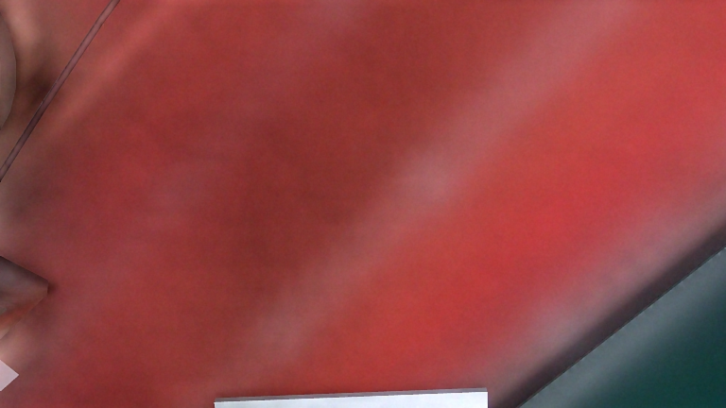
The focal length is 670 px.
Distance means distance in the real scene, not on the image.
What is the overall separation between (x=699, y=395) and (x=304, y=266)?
0.098 m

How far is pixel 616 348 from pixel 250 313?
82 mm

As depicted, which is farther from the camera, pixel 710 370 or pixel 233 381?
pixel 710 370

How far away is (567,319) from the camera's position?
10.9cm

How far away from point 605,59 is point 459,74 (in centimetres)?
2.1

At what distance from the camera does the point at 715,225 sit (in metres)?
0.103

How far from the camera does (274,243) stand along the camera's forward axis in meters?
0.106

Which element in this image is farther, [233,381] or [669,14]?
[233,381]

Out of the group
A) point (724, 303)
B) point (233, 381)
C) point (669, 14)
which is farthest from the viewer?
point (724, 303)

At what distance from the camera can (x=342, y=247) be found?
0.106m

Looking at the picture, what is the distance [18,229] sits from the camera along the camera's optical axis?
4.17 inches

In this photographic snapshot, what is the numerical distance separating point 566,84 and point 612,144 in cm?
1.2

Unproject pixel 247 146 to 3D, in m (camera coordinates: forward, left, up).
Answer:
(0.101, 0.017, 0.009)

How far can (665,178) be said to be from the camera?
0.101 metres

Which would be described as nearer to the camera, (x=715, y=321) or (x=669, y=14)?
(x=669, y=14)

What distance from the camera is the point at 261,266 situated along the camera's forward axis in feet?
0.351

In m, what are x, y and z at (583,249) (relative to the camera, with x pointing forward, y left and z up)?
(0.105, -0.034, -0.007)

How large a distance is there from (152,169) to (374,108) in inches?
1.38

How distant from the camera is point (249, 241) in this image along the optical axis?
0.347 ft

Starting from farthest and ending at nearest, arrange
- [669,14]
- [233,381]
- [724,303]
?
1. [724,303]
2. [233,381]
3. [669,14]

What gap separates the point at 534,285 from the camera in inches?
4.21

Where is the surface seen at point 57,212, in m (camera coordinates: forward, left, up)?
(0.105, 0.048, -0.001)
